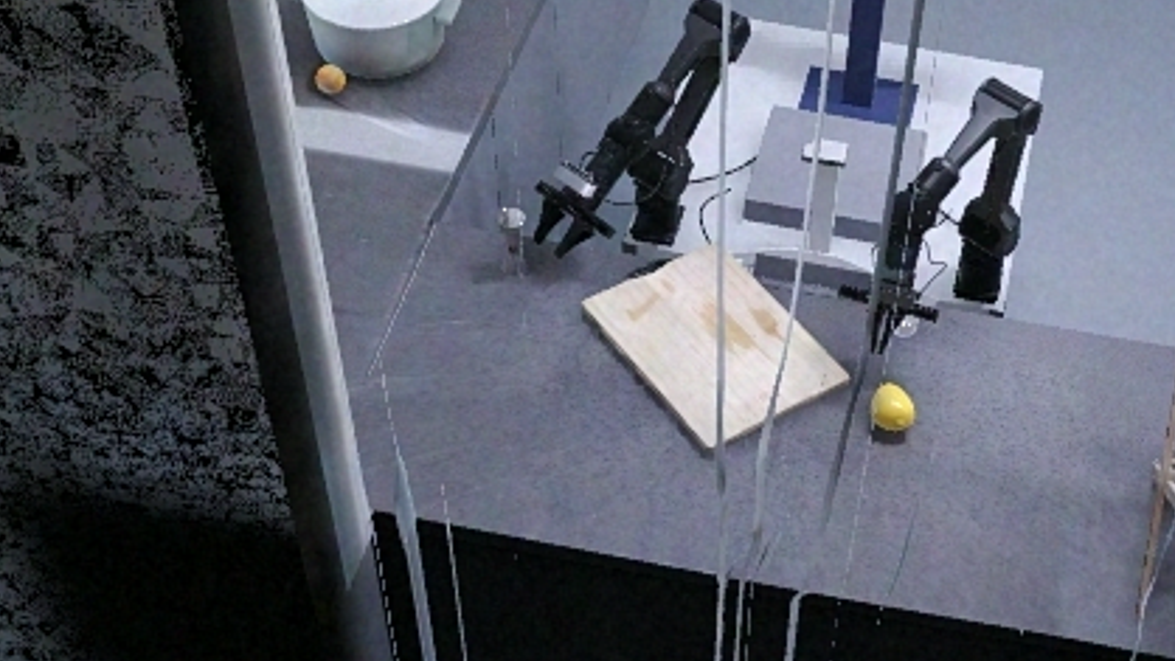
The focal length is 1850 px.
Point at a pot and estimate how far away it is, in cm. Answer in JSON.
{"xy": [355, 43], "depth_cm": 331.2}
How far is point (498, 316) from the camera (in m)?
3.035
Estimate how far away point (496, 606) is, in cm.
290.4
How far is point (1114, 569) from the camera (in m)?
2.785
